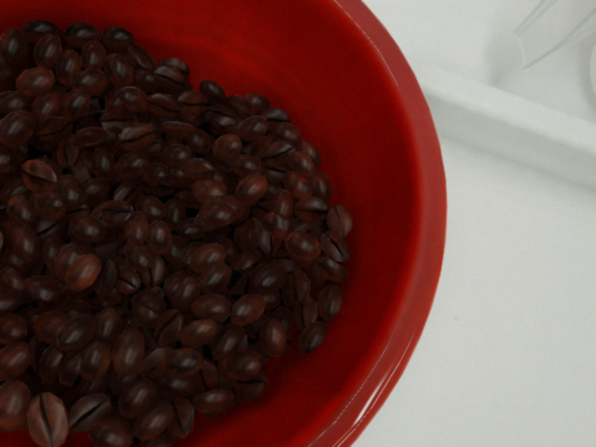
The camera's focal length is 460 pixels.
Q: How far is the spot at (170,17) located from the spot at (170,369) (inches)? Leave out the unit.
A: 4.3
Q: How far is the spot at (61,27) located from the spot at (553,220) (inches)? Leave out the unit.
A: 7.4
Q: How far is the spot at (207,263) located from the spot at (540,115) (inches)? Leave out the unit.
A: 5.0
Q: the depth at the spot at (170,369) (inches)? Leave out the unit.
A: 4.6
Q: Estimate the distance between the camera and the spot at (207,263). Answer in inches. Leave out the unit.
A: 5.1
